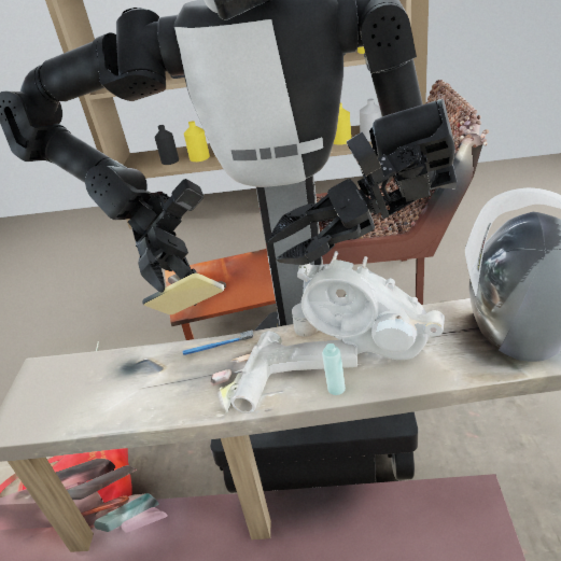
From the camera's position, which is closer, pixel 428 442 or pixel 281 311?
pixel 281 311

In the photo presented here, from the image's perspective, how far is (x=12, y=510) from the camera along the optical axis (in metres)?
1.470

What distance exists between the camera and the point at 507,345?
3.734 feet

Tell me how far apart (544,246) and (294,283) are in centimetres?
71.1

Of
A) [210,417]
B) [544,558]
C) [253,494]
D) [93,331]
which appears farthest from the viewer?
[93,331]

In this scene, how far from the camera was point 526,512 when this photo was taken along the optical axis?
5.158 ft

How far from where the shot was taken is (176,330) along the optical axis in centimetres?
246.7

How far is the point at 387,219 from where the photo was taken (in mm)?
2243

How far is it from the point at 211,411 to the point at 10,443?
0.423 m

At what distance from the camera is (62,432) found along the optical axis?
1.159 meters

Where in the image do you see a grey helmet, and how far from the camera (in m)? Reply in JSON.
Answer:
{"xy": [508, 297], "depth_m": 1.066}

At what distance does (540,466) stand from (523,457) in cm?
5.3

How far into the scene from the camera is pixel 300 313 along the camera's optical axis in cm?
127.8

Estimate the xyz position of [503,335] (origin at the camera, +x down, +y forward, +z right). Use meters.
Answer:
(0.112, 1.126, 0.453)

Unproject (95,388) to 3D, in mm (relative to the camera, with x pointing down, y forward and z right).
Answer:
(243, 1255, -417)

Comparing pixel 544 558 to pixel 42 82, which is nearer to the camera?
pixel 42 82

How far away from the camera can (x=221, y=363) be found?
126.7cm

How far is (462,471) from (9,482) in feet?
4.697
